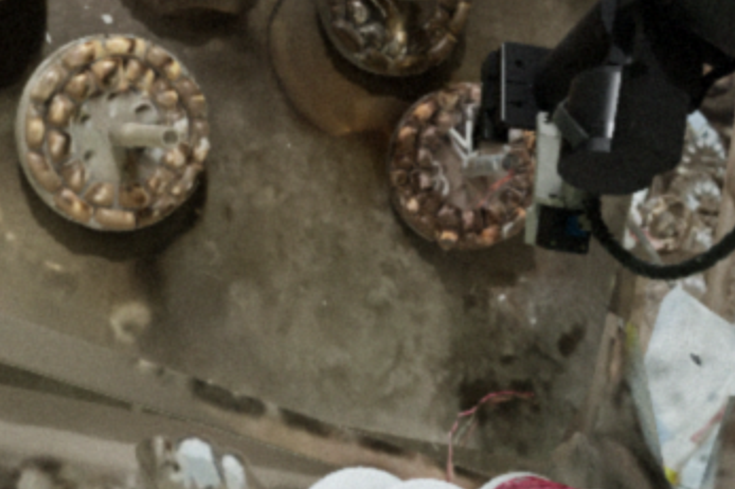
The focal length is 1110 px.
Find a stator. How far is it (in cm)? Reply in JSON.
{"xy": [85, 117], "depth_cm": 79.9}
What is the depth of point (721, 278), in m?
1.73
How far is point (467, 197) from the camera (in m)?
0.96
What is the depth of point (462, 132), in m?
0.95
